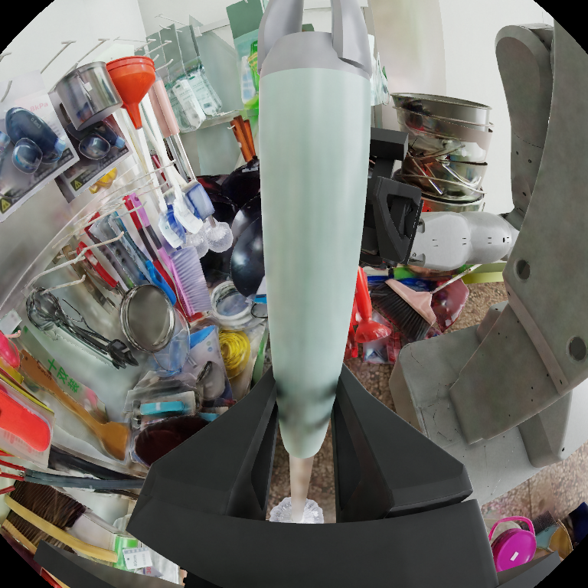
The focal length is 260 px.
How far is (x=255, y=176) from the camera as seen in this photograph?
39.54 inches

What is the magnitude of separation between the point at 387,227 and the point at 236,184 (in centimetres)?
100.9

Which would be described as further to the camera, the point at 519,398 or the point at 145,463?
the point at 145,463

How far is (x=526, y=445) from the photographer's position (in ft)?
1.296

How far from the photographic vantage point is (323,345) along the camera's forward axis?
0.072 meters

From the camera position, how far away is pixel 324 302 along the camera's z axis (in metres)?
0.064

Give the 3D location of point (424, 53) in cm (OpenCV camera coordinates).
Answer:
(51.2, -94.2, 62.1)

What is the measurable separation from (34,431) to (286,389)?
30.7 centimetres

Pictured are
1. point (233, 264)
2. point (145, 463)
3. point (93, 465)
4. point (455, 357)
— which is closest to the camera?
point (93, 465)

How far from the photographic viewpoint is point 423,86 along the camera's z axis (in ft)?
2.394

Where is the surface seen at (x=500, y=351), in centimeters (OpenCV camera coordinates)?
(36.9, 10.2, 35.7)

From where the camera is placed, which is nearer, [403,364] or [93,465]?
[93,465]

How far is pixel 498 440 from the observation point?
441mm

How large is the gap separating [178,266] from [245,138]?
0.538m

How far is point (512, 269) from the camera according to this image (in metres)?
0.249

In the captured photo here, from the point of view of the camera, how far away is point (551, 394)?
8.80 inches

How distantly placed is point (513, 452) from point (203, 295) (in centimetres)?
100.9
